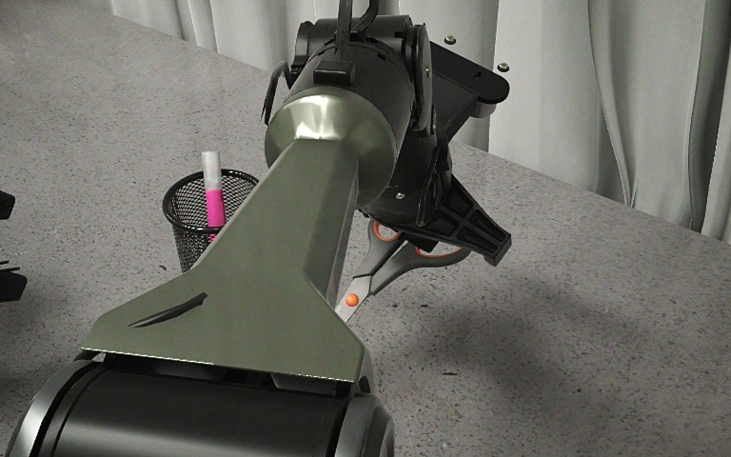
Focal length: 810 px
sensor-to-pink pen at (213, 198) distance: 70.8 centimetres
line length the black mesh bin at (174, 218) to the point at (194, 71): 46.4 centimetres
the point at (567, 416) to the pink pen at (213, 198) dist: 34.5 centimetres
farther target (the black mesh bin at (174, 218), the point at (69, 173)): the point at (69, 173)
